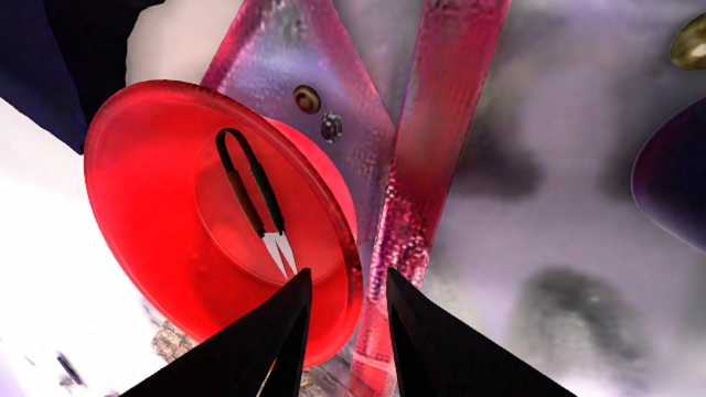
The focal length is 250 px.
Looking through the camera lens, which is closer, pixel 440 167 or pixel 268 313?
pixel 268 313

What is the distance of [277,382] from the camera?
8.2cm

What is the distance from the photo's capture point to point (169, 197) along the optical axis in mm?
167

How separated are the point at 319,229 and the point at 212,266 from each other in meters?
0.09

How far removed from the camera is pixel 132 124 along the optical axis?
0.12 metres

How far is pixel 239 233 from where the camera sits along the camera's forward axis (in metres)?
0.18

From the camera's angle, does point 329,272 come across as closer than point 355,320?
No

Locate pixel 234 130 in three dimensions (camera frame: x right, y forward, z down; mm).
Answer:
(-66, 142, -38)

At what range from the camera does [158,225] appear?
0.17 m

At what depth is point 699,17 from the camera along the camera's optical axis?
77 millimetres

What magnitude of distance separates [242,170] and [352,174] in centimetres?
7.2

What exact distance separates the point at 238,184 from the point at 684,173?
18.9cm

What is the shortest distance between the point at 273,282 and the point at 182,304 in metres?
0.06

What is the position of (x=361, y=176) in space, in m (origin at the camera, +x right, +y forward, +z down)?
(0.004, 0.136, -0.012)

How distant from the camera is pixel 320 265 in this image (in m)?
0.17

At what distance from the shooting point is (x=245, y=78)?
13.5 centimetres

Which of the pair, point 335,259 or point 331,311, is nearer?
point 331,311
